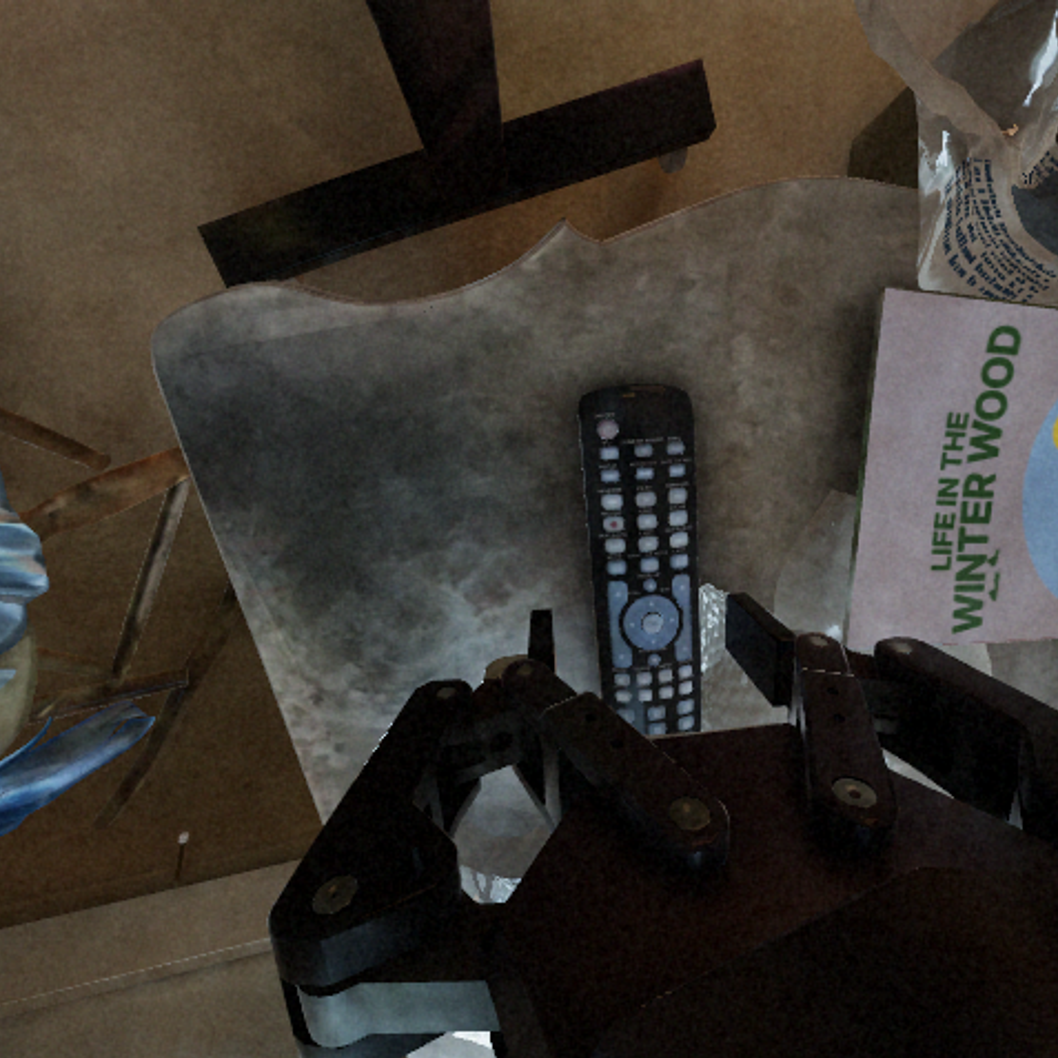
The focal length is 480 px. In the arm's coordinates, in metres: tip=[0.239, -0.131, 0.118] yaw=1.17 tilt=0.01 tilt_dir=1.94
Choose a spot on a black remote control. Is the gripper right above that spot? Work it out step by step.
Black remote control: pixel (648, 653)
Spot straight below the gripper: (618, 586)
Gap right in the picture ≈ 0.014 m
Gap up in the picture ≈ -0.032 m
Picture right, in the arm's axes = (cos(yaw), sin(yaw)) = (cos(1.17), sin(1.17)) = (0.390, 0.921)
Picture up, in the arm's axes = (-sin(yaw), cos(yaw)) = (-0.921, 0.390)
Move = gap right × picture right + gap up × picture up = 0.014 × (0.390, 0.921) + (-0.032) × (-0.921, 0.390) = (0.035, 0.000) m
Target = tip + move = (0.239, -0.131) + (0.035, 0.000) = (0.274, -0.131) m
Distance to move = √(0.035² + 0.000²) = 0.035 m
Lined up (within 0.02 m)? 0.035 ≥ 0.02, so no
